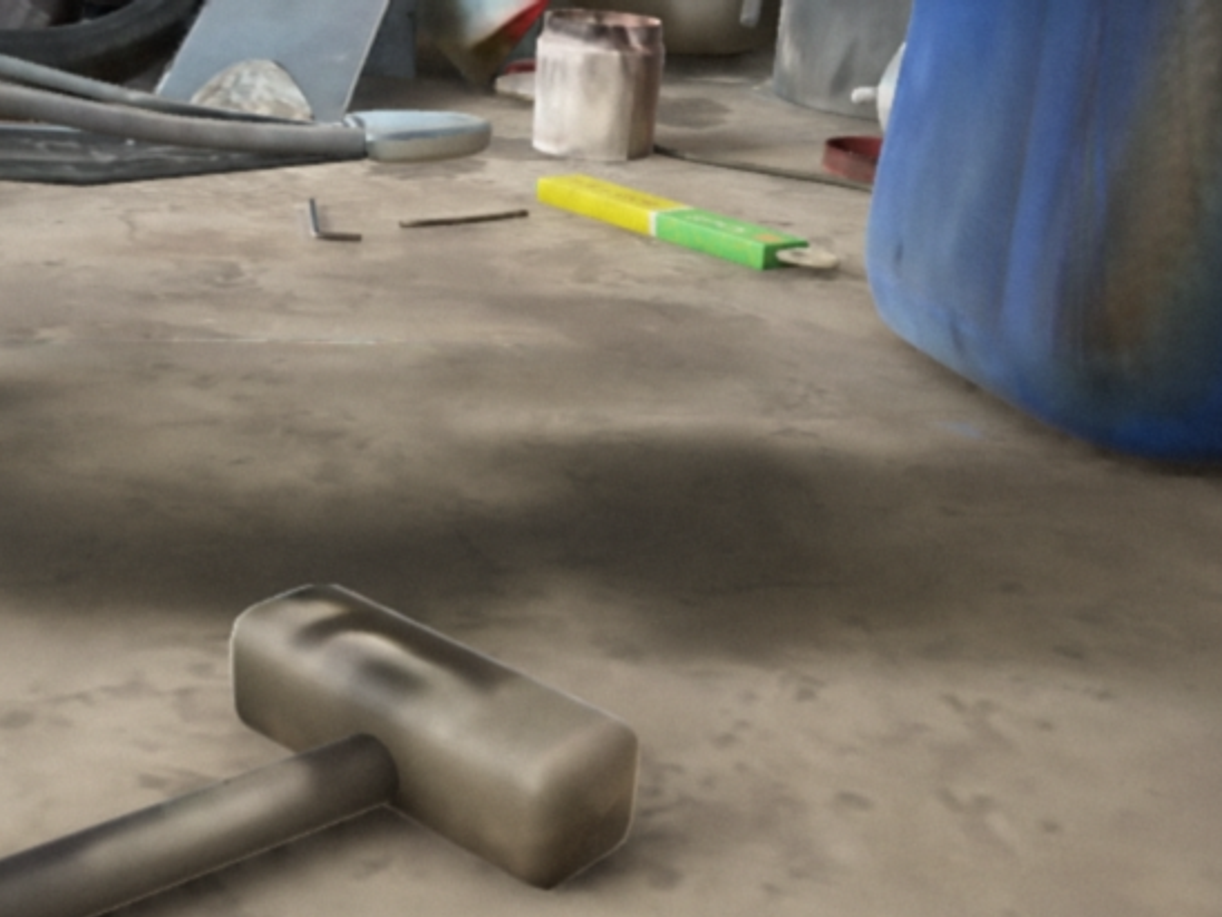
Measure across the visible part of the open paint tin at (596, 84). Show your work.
True size ≈ 9.7 cm
Opposite edges: (535, 81), (659, 89)
Apparent size = √((659 − 535)² + (89 − 81)²) = 124 px
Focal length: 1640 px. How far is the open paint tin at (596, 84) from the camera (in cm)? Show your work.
Depth = focal length × true size / apparent size = 1640 × 9.7 / 124 = 128.3 cm
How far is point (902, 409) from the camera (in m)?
0.780
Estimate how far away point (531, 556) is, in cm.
59.7
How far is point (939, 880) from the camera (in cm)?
43.0
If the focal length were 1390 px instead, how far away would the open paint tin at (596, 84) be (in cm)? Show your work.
Depth = focal length × true size / apparent size = 1390 × 9.7 / 124 = 108.7 cm
